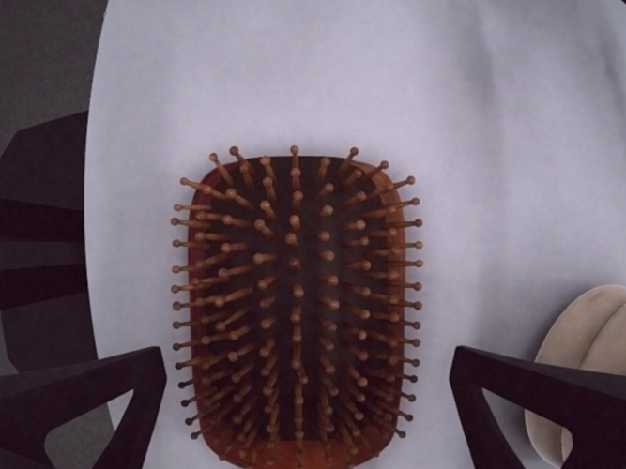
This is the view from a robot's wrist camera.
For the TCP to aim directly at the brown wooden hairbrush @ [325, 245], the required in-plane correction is 0.6 centimeters to the right and 3.6 centimeters up.
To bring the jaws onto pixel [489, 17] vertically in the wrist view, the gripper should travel 15.3 centimeters up.
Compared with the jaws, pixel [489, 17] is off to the right.
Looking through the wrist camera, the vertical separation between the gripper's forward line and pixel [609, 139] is 9.4 centimeters up.
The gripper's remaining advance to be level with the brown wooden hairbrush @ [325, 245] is 1.8 centimeters.
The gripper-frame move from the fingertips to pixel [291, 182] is 0.6 centimeters to the left, 5.6 centimeters up and 2.9 centimeters forward.
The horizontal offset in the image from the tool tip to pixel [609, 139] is 18.0 centimeters to the right.
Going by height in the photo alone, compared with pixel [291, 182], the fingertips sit lower.
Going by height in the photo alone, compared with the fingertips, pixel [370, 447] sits lower.
